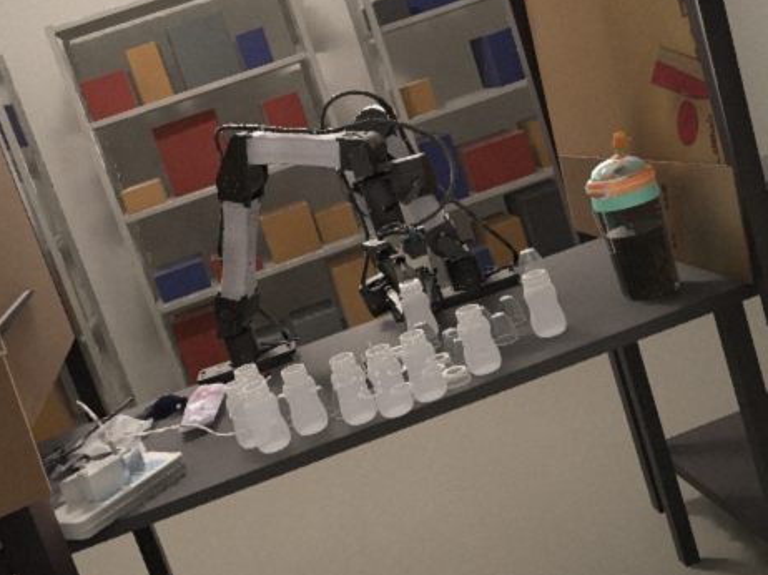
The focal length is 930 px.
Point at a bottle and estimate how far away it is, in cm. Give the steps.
Location: (424, 373)
Endpoints: (410, 330), (433, 400)
Span in pixels = √((433 - 410)² + (400 - 330)²) = 74 px
Real span ≈ 10.7 cm
Depth = focal length · real span / span in pixels = 930 · 10.7 / 74 = 134.5 cm
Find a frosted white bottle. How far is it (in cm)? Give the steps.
Location: (544, 299)
Endpoints: (538, 287), (552, 335)
Span in pixels = √((552 - 538)² + (335 - 287)²) = 50 px
Real span ≈ 7.8 cm
Depth = focal length · real span / span in pixels = 930 · 7.8 / 50 = 145.1 cm
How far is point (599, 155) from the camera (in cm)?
184.4
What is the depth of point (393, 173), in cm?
157.5
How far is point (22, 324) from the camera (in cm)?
158.4
